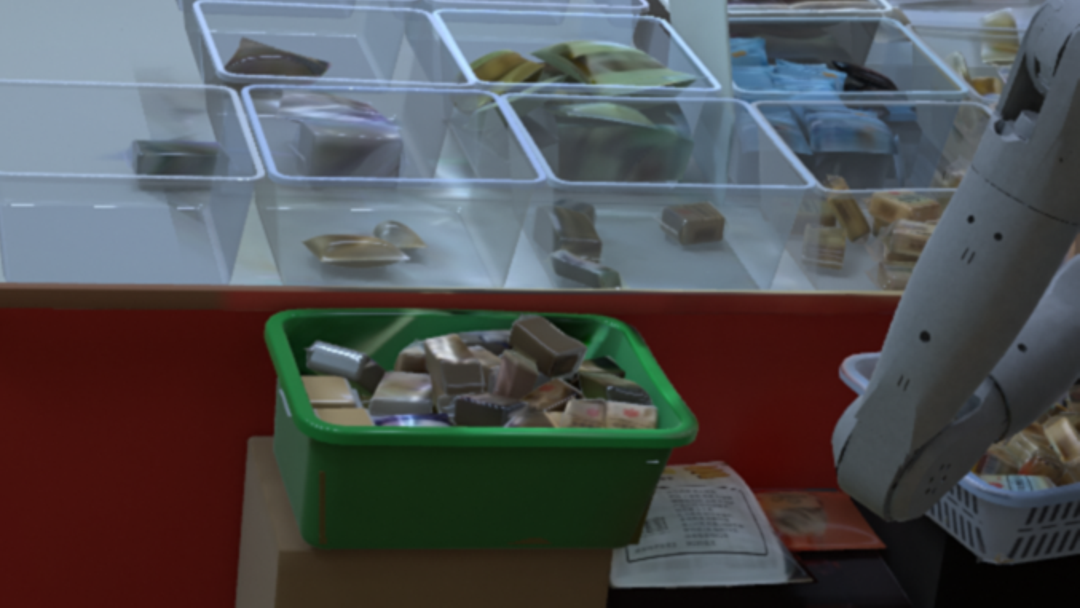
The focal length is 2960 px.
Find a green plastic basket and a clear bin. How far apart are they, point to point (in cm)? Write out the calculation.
Green plastic basket: pixel (514, 503), depth: about 301.0 cm
Clear bin: pixel (622, 208), depth: about 322.4 cm
Offset in the image plane: about 32.8 cm
Depth offset = 322.4 - 301.0 = 21.4 cm
Total distance = sqrt(offset in the image plane^2 + depth offset^2) = sqrt(32.8^2 + 21.4^2) = 39.2 cm
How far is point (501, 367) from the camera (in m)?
3.119
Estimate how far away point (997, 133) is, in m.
2.646
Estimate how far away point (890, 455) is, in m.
2.712
